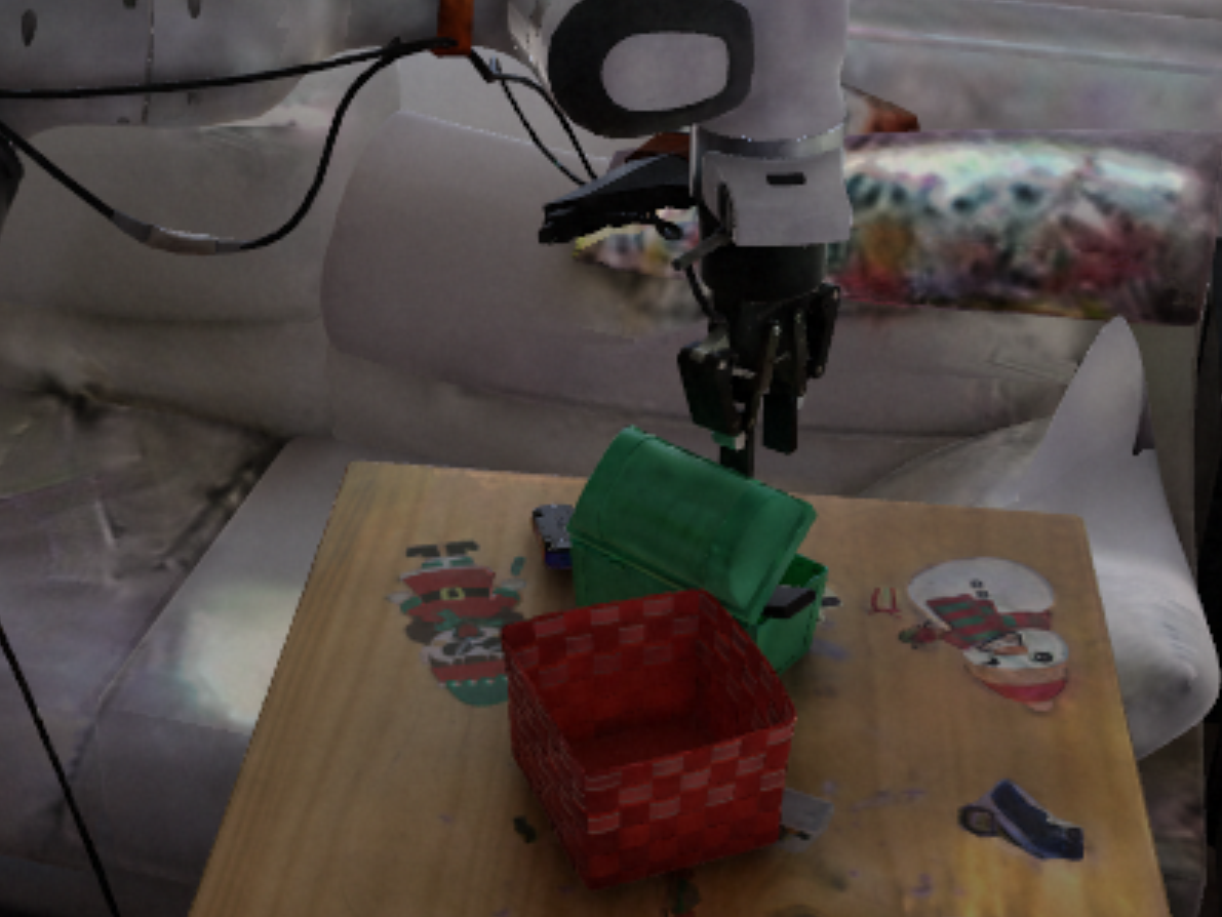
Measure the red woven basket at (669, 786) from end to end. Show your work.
Physical size ≈ 15.6 cm
Edge pixels: (519, 766), (787, 695)
Apparent size = √((787 - 519)² + (766 - 695)²) = 277 px
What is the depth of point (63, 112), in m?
1.053
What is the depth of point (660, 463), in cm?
120.2
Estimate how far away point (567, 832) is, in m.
1.075
